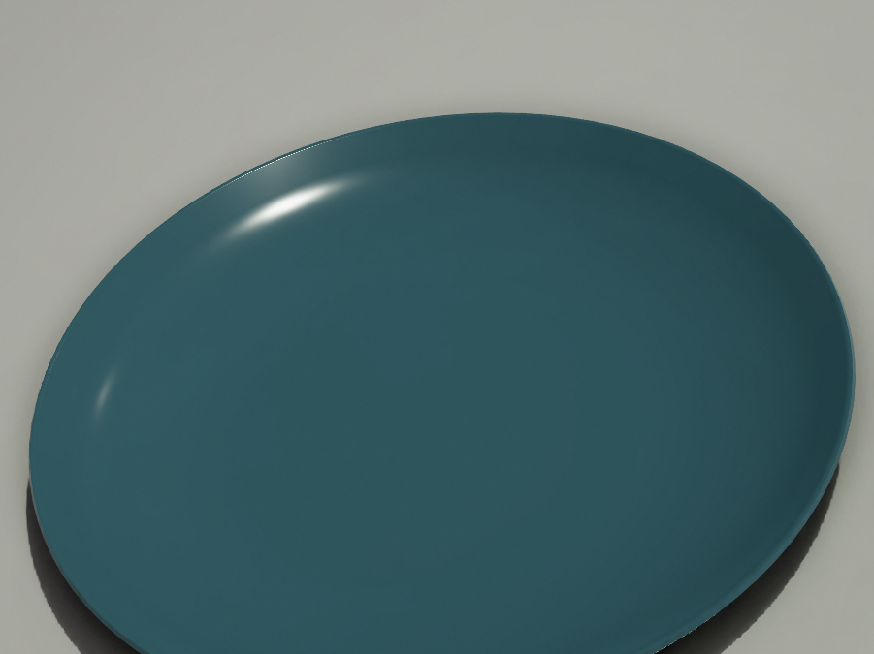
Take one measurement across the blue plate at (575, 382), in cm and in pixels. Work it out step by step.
Real size ≈ 9.9 cm
Edge pixels: (32, 498), (851, 334)
Size in the image = sqrt((851 - 32)^2 + (498 - 334)^2) = 835 px
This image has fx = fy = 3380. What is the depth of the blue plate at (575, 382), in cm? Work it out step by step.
Distance from the camera = focal length * real size / size in the image = 3380 * 9.9 / 835 = 40.1 cm
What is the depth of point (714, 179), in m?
0.419
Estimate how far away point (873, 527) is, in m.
0.387
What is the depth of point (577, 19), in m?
0.459
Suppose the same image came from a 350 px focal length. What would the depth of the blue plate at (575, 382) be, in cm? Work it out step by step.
Distance from the camera = focal length * real size / size in the image = 350 * 9.9 / 835 = 4.1 cm
